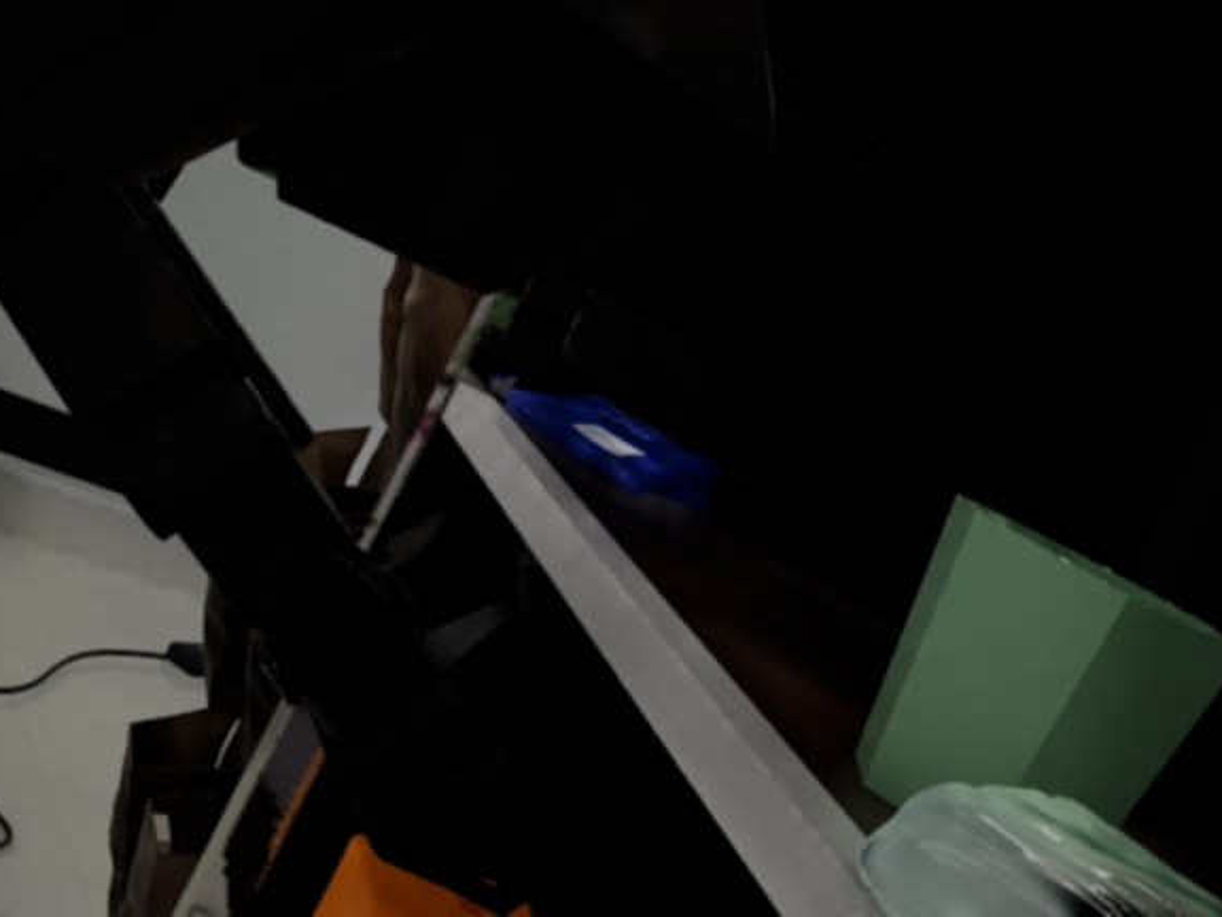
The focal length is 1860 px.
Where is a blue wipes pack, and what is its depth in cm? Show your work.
Location: (569, 419)
Opposite edges: (524, 390), (706, 496)
Size in the image = √((706 - 524)² + (496 - 390)²) = 211 px
Actual size ≈ 10.4 cm
Distance = focal length × actual size / size in the image = 1860 × 10.4 / 211 = 91.7 cm
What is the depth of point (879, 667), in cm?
70.4
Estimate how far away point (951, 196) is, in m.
0.97
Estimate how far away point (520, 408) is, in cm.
87.0
